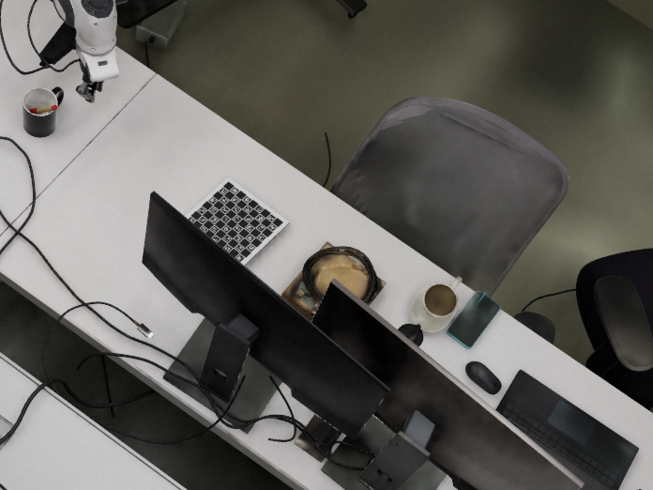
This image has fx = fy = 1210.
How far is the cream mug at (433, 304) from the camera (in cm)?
285.6
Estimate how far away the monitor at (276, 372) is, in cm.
264.1
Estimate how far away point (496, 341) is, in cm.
292.8
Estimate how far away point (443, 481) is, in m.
2.746
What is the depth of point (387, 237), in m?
2.999
